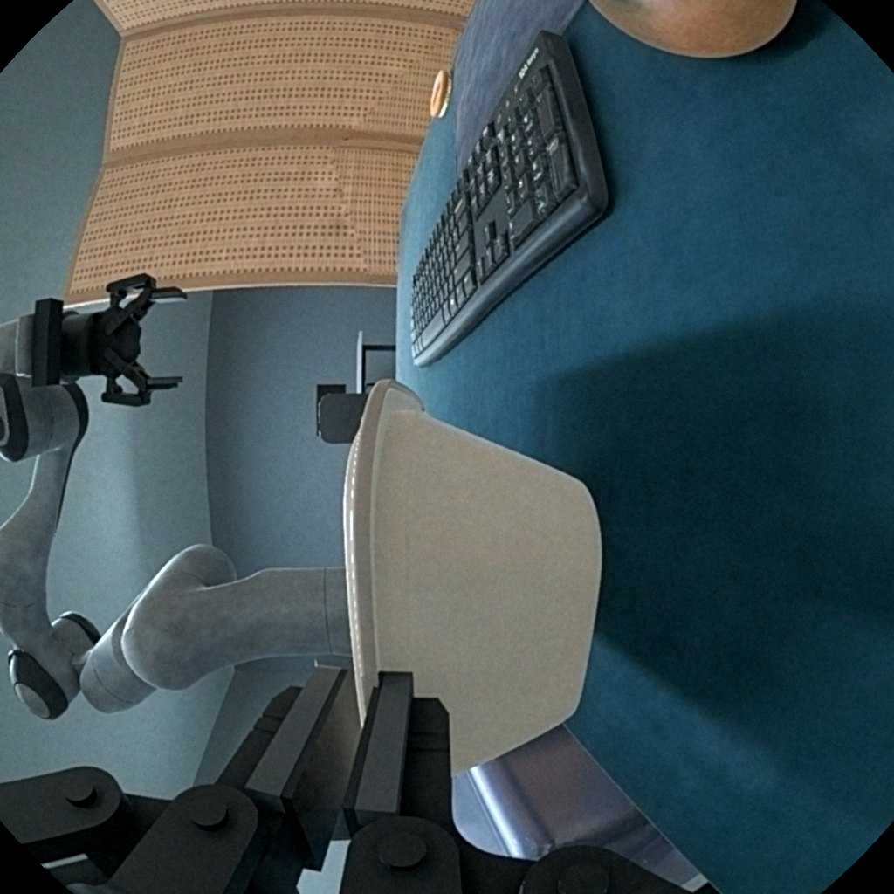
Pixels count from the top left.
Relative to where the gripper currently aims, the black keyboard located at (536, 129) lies 7 cm right and 23 cm up.
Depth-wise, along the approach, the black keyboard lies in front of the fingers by 11 cm.
